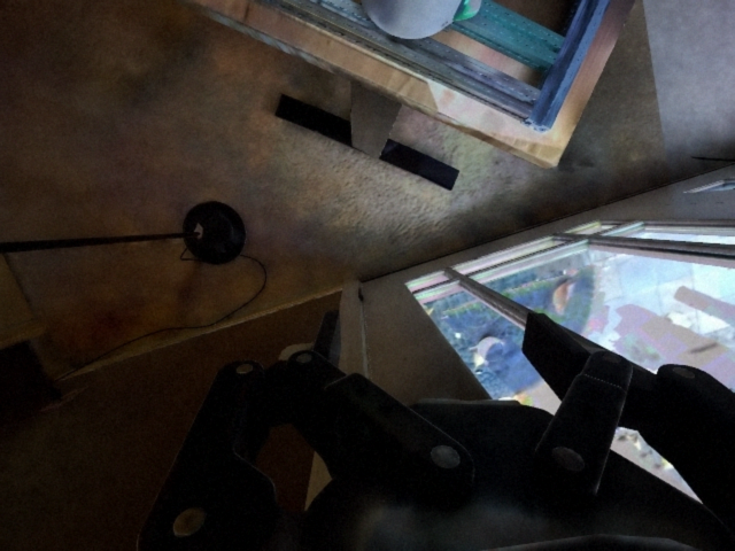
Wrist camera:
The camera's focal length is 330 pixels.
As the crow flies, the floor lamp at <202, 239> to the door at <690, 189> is 160.2 centimetres.
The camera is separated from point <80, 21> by 108.8 centimetres.
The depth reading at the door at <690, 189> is 104.1 centimetres.
